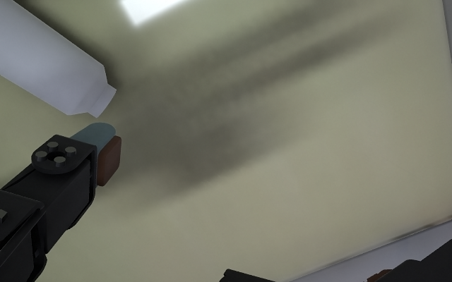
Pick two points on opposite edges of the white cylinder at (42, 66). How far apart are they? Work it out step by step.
True size ≈ 4.4 cm
Edges: (26, 90), (64, 37)
Size in the image = sqrt((64 - 26)^2 + (90 - 37)^2) = 65 px
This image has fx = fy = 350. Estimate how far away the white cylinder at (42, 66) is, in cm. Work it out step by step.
Depth = focal length * true size / size in the image = 350 * 4.4 / 65 = 23.7 cm
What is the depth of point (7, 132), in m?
0.294
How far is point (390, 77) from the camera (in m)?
0.300
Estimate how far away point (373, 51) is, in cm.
28.8
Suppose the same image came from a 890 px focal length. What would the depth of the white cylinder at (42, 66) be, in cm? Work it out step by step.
Depth = focal length * true size / size in the image = 890 * 4.4 / 65 = 60.2 cm
